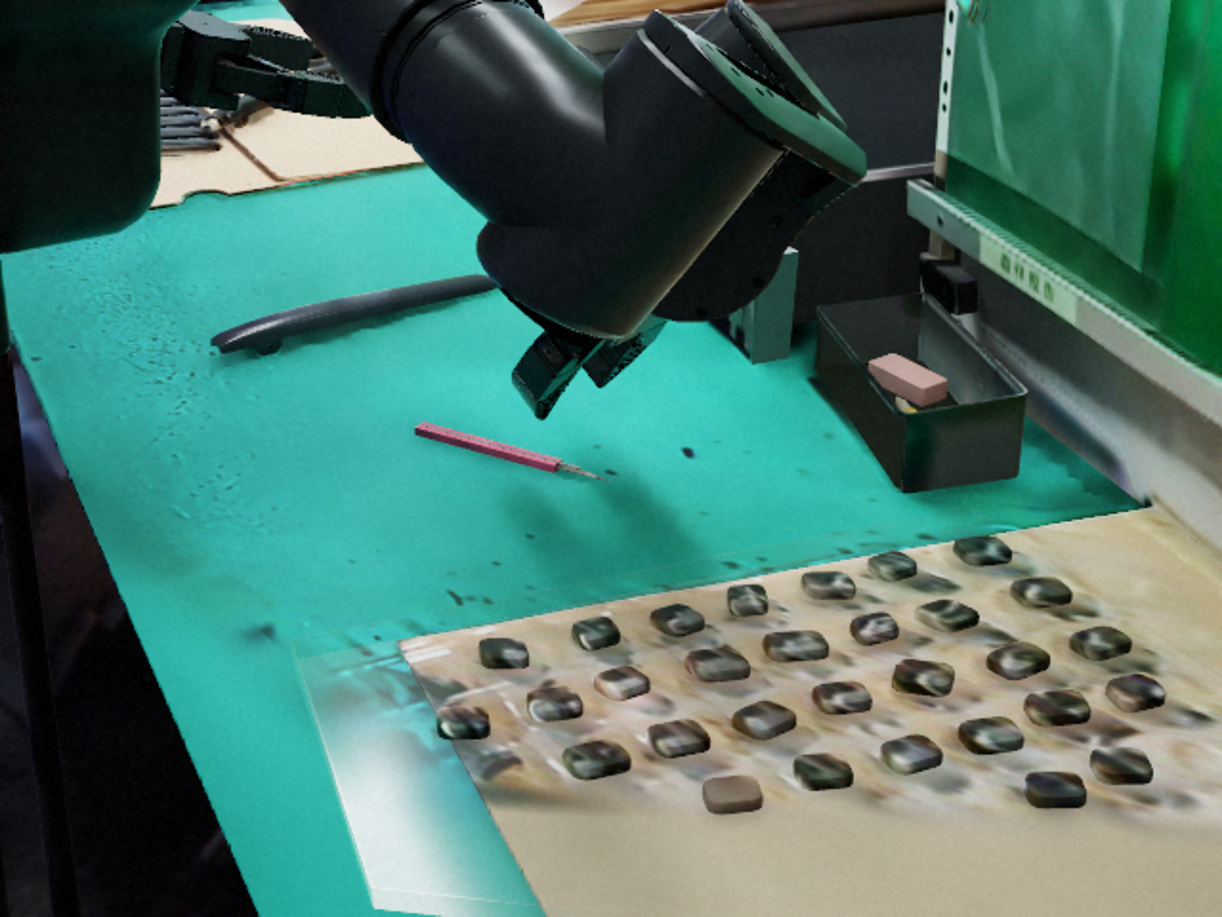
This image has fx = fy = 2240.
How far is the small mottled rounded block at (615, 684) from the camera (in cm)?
123.0
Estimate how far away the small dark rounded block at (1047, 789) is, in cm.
113.8
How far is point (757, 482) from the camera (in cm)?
146.2
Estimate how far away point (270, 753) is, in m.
1.191
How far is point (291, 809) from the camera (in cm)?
114.8
